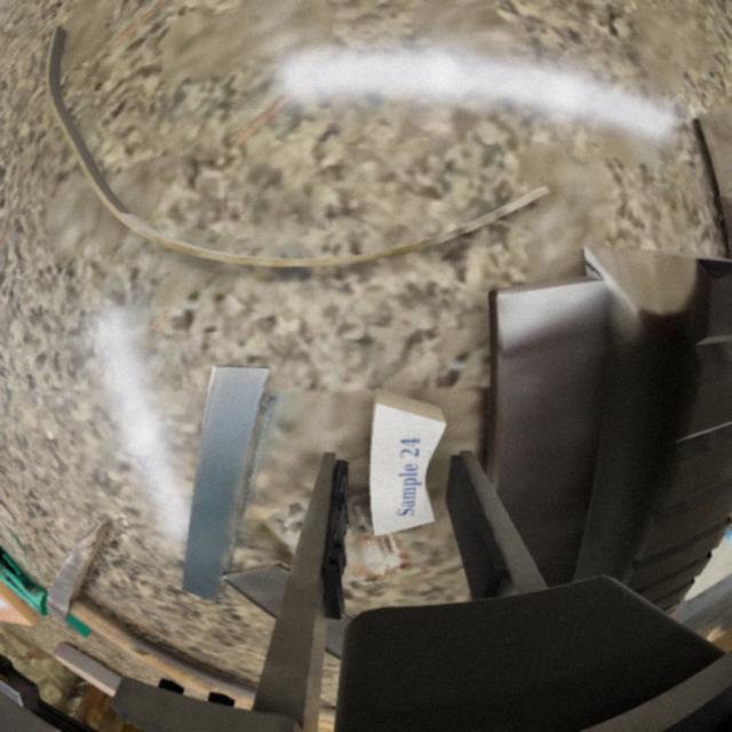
I need to center on the curved tan strip at (102, 190). Shift left or right? left
distance left right from fingers to the short blue-grey metal strip at (200, 571)? Use metres. Use signs: + is right. -0.092
how far from the surface at (561, 167) are the gripper tips right now
Use metres. 0.116
